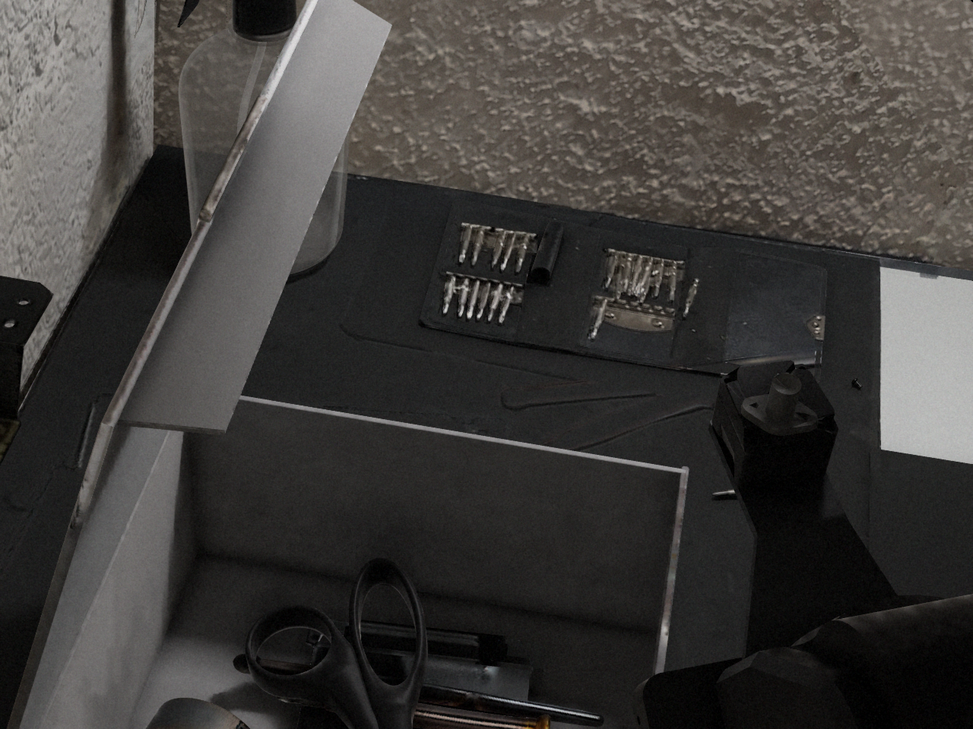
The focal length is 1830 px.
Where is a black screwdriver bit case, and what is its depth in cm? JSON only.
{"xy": [508, 261], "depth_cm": 95.8}
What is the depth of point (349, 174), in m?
1.014
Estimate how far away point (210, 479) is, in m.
0.761
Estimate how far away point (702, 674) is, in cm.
46.3
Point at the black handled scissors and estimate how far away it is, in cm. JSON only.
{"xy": [357, 692], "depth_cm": 69.9}
